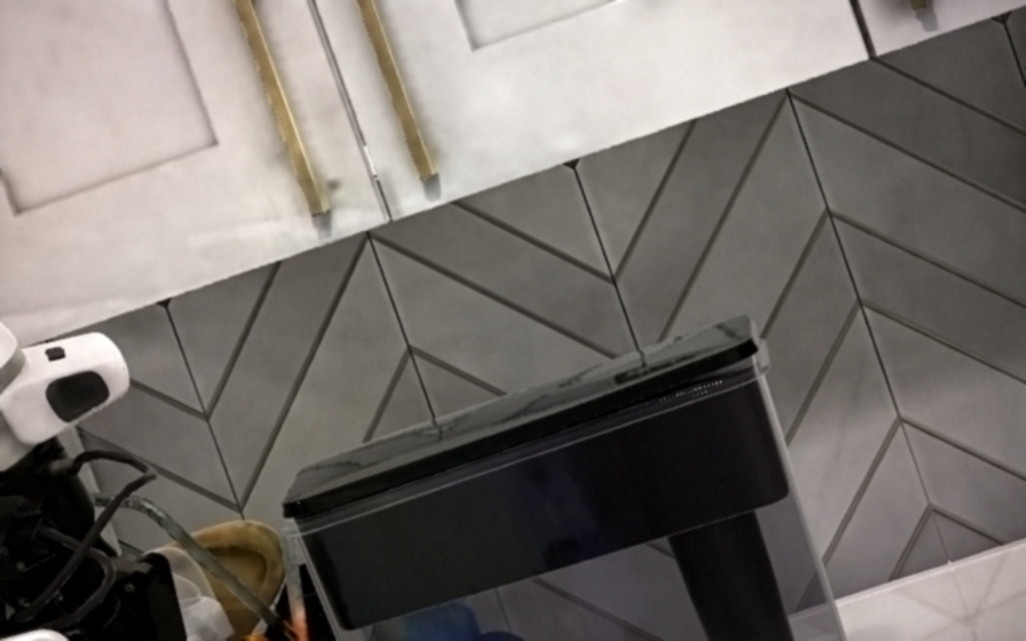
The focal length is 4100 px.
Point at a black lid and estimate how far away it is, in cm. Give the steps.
Location: (470, 429)
Edge pixels: (284, 496), (757, 334)
Apparent size = sqrt((757 - 284)^2 + (496 - 334)^2) = 500 px
Actual size: about 28.2 cm
Depth = focal length * actual size / apparent size = 4100 * 28.2 / 500 = 231.2 cm
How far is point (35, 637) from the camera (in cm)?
177.3
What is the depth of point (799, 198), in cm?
275.4
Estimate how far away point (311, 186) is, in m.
2.431
